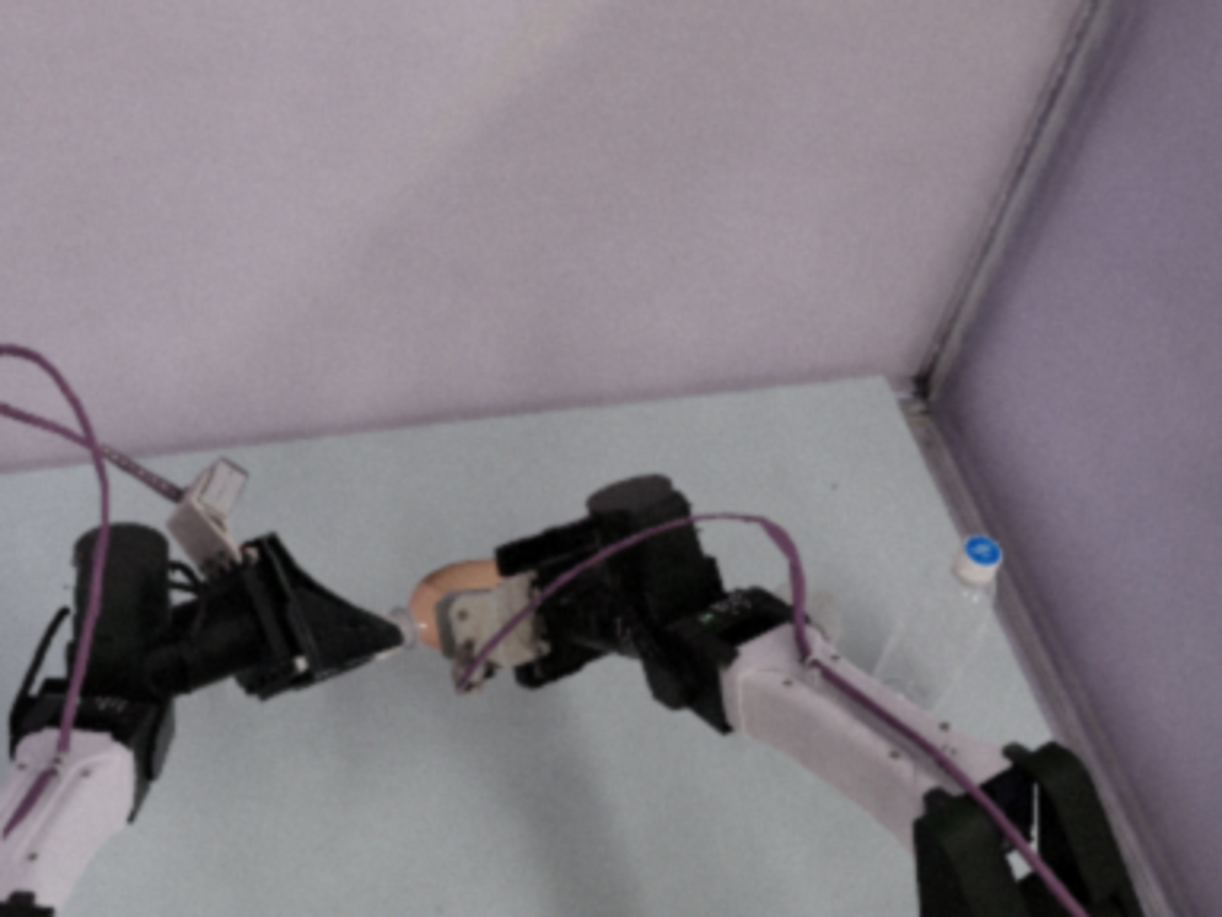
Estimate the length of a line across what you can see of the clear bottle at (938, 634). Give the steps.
Actual size ≈ 6.5 cm
Edge pixels: (895, 617), (976, 650)
Size in pixels = √((976 − 895)² + (650 − 617)²) = 87 px
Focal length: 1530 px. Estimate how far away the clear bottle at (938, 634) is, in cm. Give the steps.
Depth = focal length × actual size / size in pixels = 1530 × 6.5 / 87 = 114.3 cm
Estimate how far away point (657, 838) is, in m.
1.178
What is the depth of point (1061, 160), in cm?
125.6
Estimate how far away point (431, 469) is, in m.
1.377
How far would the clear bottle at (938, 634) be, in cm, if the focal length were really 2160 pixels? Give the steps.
Depth = focal length × actual size / size in pixels = 2160 × 6.5 / 87 = 161.4 cm
